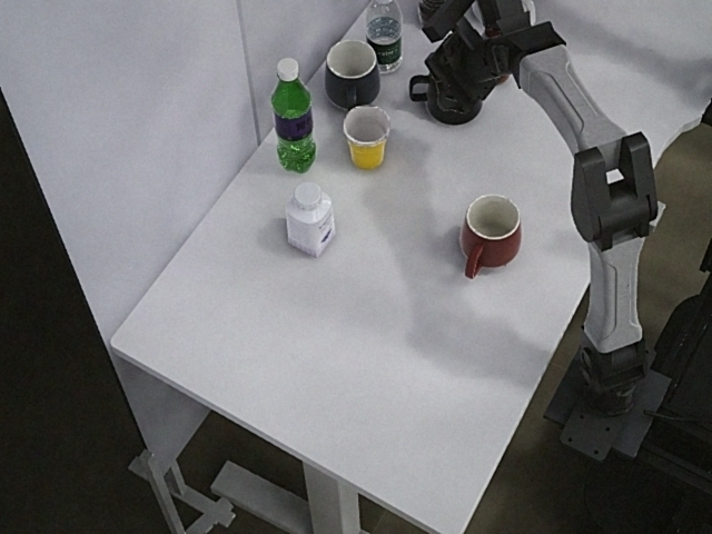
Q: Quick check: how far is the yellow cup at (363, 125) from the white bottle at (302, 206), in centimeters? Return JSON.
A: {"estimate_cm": 23}
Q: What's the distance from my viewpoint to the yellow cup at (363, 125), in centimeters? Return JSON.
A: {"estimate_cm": 211}
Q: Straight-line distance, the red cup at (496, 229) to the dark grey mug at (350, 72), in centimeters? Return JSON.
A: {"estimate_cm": 38}
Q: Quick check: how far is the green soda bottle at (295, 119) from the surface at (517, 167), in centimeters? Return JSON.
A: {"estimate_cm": 38}
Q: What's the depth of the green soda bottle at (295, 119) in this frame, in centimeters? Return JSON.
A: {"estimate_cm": 200}
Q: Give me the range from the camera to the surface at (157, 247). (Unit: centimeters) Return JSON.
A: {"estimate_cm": 200}
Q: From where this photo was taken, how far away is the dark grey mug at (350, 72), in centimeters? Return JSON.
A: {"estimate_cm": 222}
